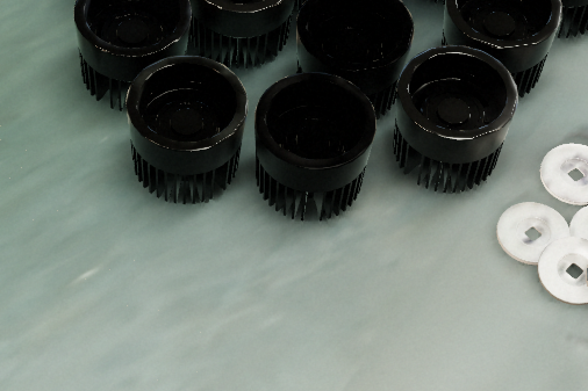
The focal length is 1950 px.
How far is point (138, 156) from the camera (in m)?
0.96
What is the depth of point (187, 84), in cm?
97.3
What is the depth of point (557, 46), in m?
1.04
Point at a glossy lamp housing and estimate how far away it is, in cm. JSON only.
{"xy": [436, 92], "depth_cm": 97.8}
